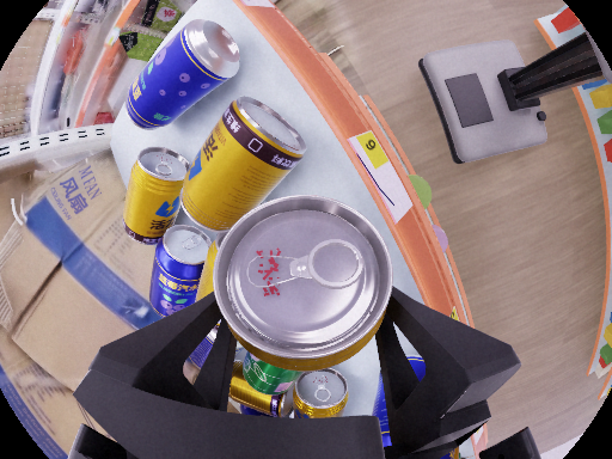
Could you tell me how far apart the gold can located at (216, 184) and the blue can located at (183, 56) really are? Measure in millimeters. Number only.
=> 106
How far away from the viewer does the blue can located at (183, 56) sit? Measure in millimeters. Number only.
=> 127
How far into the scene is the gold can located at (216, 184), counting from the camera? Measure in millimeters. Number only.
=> 148
